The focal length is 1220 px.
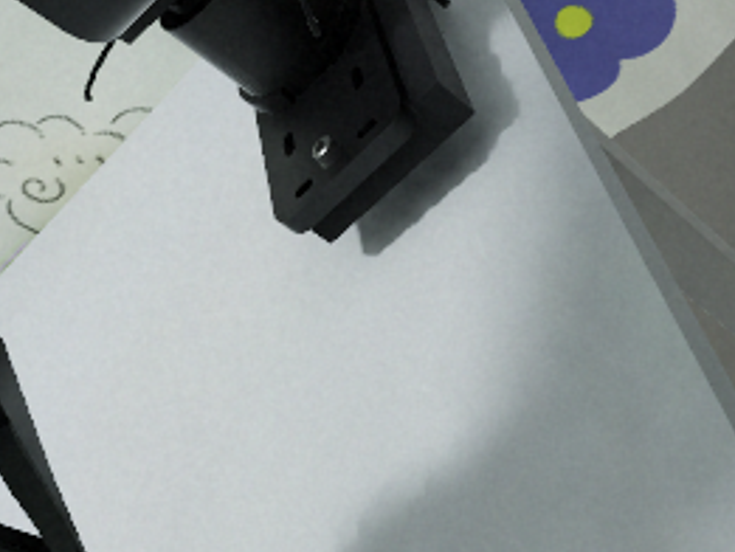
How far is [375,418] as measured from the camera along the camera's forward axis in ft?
1.50

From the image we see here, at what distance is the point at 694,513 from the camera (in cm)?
33.7

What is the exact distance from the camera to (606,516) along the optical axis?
357 mm

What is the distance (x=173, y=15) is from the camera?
51.9cm

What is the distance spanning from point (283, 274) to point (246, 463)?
3.79 inches

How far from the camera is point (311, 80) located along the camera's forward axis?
526 mm

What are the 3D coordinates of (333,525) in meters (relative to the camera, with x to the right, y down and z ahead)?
(-0.013, 0.091, 0.441)

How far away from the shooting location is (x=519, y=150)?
476 mm

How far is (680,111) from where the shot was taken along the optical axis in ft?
5.14

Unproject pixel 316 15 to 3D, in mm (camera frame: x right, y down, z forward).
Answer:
(-22, -107, 516)

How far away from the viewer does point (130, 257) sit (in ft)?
2.25

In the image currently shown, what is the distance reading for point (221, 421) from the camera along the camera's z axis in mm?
532

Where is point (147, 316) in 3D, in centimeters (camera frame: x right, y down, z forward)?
(-11.6, 2.2, 63.5)
